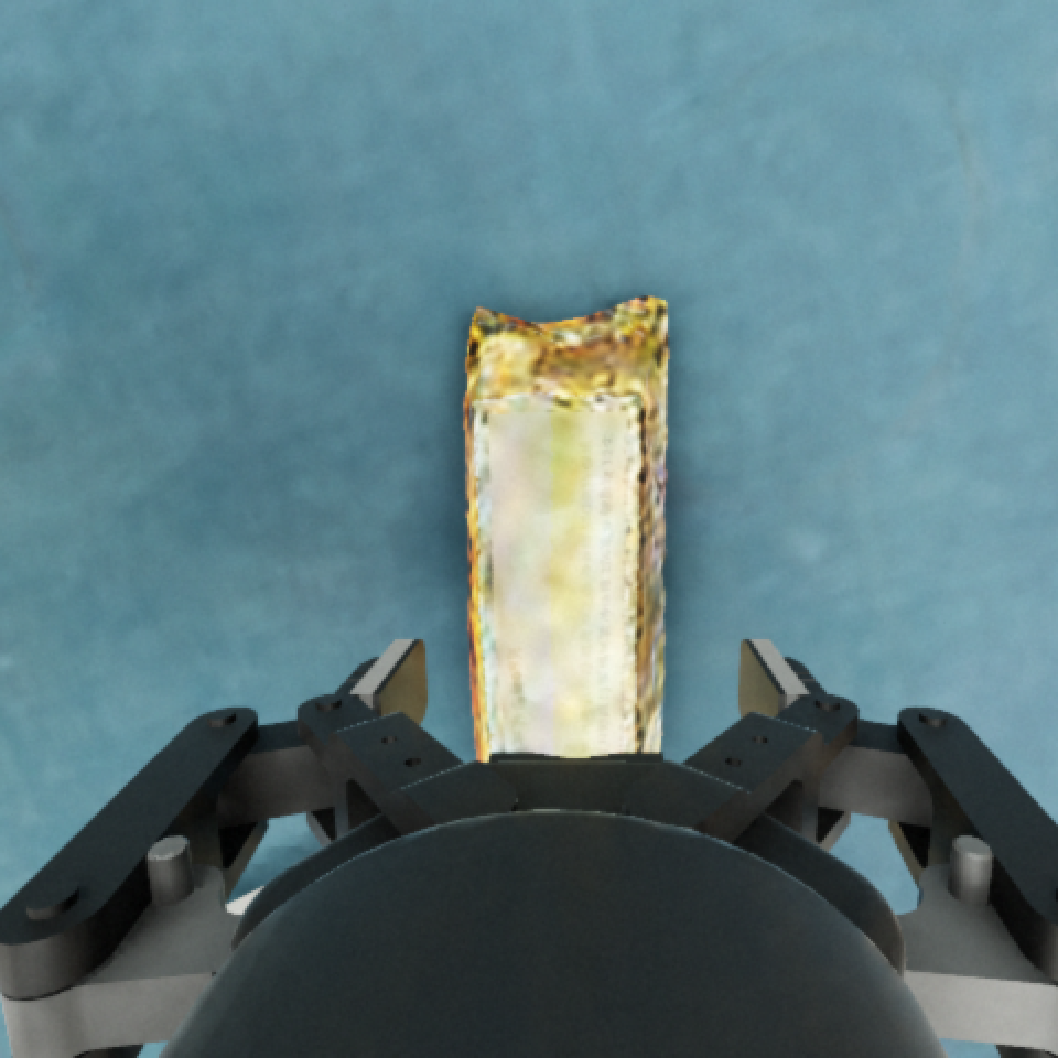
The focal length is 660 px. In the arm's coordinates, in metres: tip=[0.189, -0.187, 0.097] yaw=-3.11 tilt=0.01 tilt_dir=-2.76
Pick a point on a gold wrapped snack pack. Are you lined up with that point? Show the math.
Gold wrapped snack pack: pixel (536, 657)
Where the gripper would land: (583, 641)
Error right in the image ~ -0.015 m
Error up in the image ~ -0.005 m
Image right, in the arm's axes = (cos(yaw), sin(yaw)) = (cos(-3.11), sin(-3.11)) = (-1.000, -0.032)
Image up, in the arm's axes = (-sin(yaw), cos(yaw)) = (0.032, -1.000)
Move = error right * image right + error up * image up = -0.015 * (-1.000, -0.032) + (-0.005) * (0.032, -1.000) = (0.015, 0.005) m
New position = tip + move = (0.189, -0.187) + (0.015, 0.005) = (0.204, -0.182) m
Distance to move = sqrt(0.015**2 + 0.005**2) = 0.016 m
Lined up (within 0.02 m)? 0.016 < 0.02, so yes
